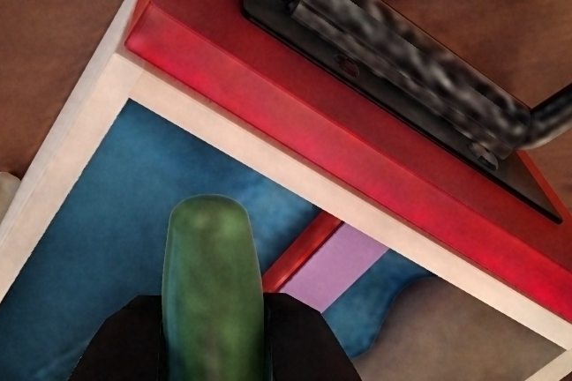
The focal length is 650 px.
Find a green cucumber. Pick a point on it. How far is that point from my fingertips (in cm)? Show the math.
Where the fingertips would meet: pixel (215, 333), depth ≈ 14.0 cm
Green cucumber: pixel (204, 263), depth ≈ 11.2 cm
Ahead = object depth - fingertip depth = 11.2 - 14.0 = -2.8 cm
Right of the fingertips ≈ -0.1 cm
Down from the fingertips ≈ -1.8 cm
Distance = sqrt(ahead^2 + right^2 + down^2) = sqrt((-2.8)^2 + (-0.1)^2 + (-1.8)^2) = 3.3 cm
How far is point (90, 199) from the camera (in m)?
0.168
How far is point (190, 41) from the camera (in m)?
0.098
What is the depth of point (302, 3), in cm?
12.9
